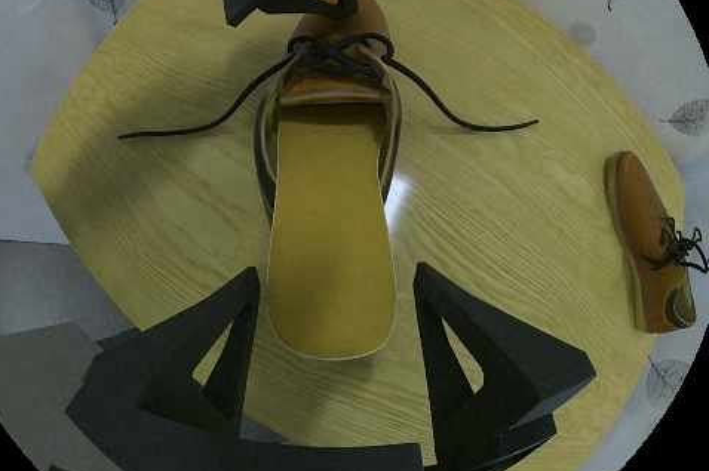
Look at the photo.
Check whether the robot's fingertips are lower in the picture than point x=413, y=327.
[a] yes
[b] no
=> [b] no
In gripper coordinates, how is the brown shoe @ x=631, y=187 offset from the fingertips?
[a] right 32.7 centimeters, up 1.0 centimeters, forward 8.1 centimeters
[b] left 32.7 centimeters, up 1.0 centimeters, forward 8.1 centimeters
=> [a] right 32.7 centimeters, up 1.0 centimeters, forward 8.1 centimeters
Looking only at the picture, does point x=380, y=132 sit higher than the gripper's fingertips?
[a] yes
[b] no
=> [a] yes
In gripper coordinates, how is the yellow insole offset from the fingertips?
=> right 0.3 centimeters, up 1.6 centimeters, forward 2.8 centimeters
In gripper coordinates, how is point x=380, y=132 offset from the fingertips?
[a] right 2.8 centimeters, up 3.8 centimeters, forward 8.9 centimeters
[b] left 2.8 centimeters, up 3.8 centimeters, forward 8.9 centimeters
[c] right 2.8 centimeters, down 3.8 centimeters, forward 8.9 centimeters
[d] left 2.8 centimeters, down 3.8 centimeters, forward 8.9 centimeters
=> [a] right 2.8 centimeters, up 3.8 centimeters, forward 8.9 centimeters
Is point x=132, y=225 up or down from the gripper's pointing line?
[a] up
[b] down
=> [b] down
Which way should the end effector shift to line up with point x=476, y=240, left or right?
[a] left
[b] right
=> [b] right
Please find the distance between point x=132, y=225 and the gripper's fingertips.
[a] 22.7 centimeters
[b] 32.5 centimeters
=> [a] 22.7 centimeters
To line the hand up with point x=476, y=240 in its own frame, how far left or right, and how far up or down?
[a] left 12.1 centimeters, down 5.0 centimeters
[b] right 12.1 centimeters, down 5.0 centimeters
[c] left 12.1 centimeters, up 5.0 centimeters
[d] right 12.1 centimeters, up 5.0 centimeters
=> [b] right 12.1 centimeters, down 5.0 centimeters
